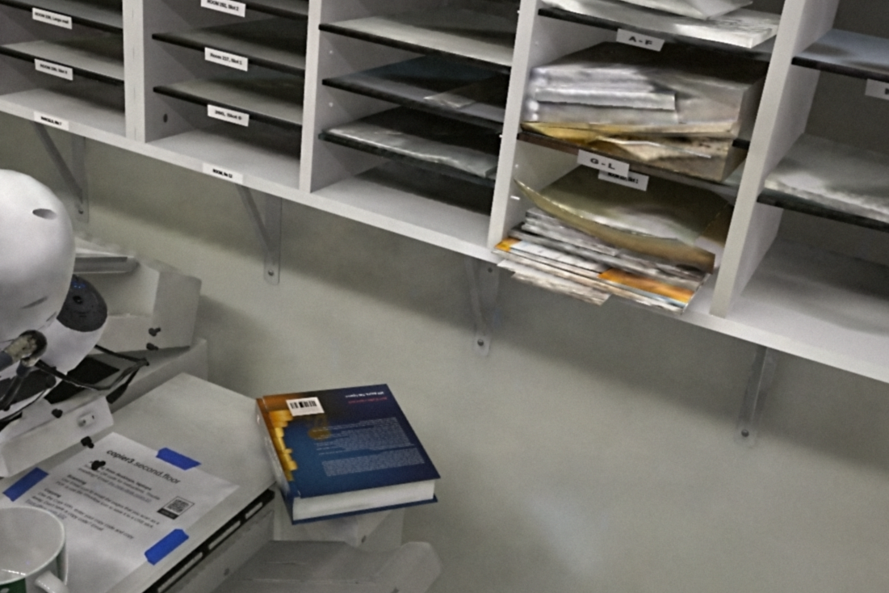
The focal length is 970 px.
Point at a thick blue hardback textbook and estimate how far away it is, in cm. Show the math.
Position in the image: (312, 451)
Opposite edges: (269, 462), (418, 438)
Size in pixels = √((418 − 269)² + (462 − 438)²) = 151 px
Physical size ≈ 19.9 cm
Depth = focal length × physical size / size in pixels = 970 × 19.9 / 151 = 127.8 cm
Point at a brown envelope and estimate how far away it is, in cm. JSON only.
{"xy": [707, 246], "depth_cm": 105.4}
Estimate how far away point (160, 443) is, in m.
1.32
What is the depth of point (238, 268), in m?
1.63
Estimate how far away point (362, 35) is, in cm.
103.3
